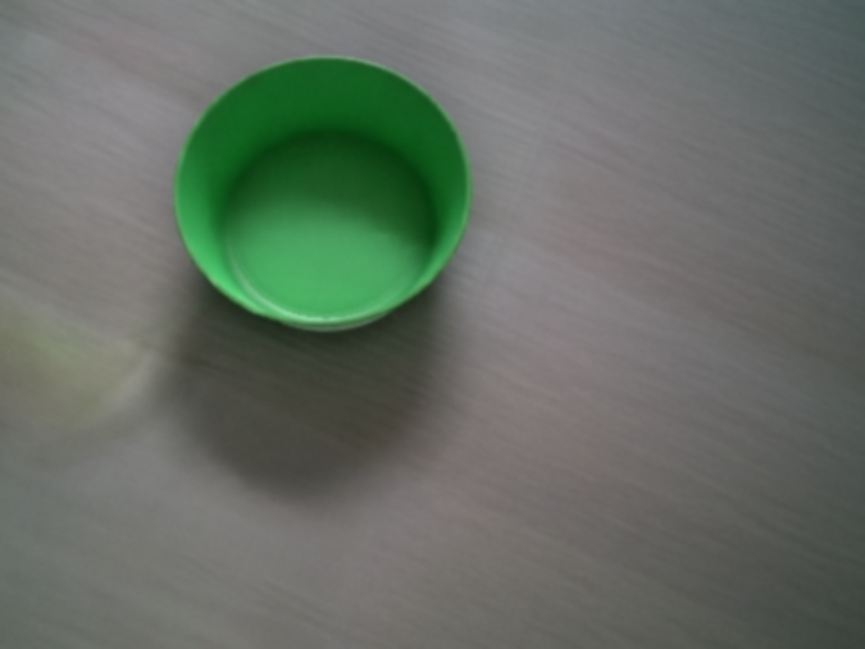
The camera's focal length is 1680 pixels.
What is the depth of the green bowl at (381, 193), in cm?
66.0
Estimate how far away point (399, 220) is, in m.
0.681
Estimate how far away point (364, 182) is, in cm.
68.7
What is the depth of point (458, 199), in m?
0.652
